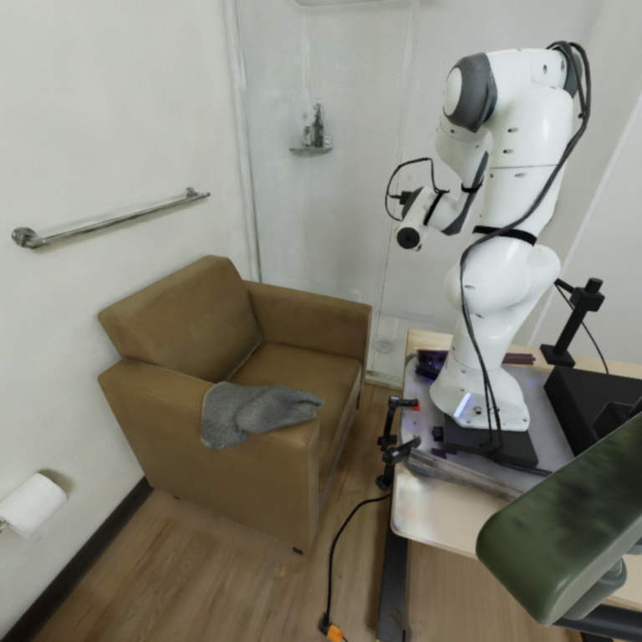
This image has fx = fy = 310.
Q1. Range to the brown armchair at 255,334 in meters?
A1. 1.51

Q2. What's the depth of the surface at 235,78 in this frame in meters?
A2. 1.37

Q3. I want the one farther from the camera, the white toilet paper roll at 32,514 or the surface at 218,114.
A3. surface at 218,114

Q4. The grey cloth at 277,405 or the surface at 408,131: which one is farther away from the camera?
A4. surface at 408,131

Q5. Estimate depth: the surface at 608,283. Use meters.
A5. 1.30

